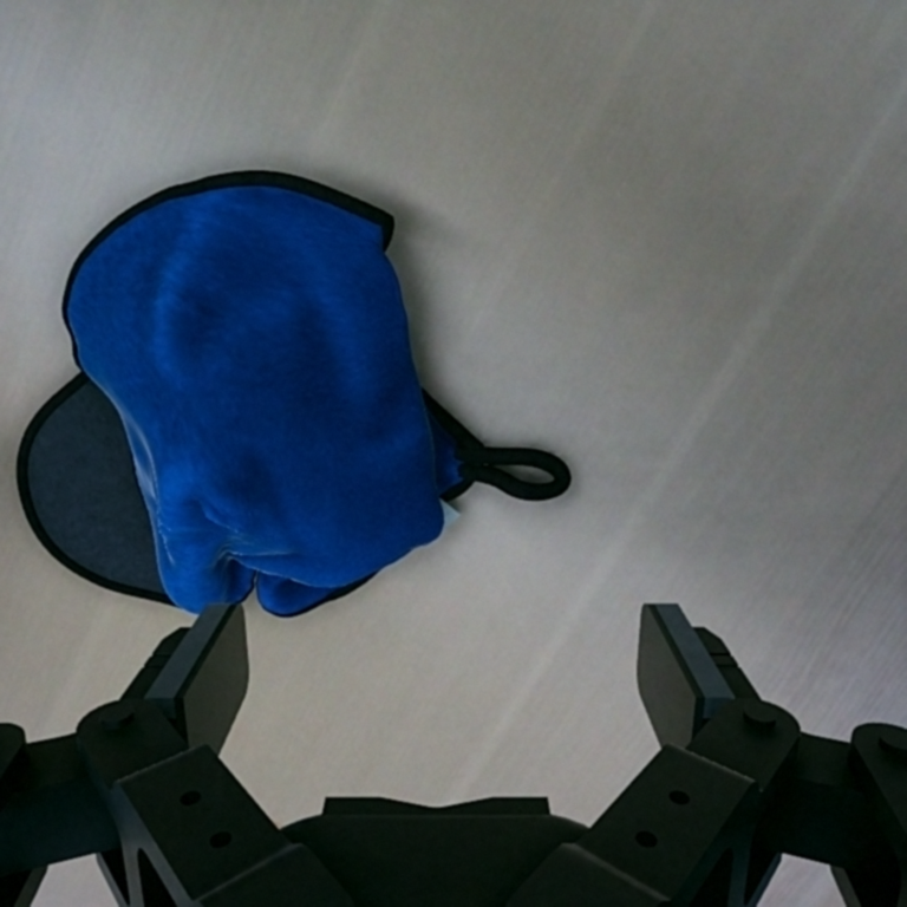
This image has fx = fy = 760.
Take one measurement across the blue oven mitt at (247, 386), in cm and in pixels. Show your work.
Real span ≈ 16.1 cm
Endpoints: (157, 192), (345, 596)
Apparent span = √((345 - 157)² + (596 - 192)²) = 446 px
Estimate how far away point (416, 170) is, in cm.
28.7
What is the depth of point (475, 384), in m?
0.310
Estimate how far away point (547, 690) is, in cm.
34.9
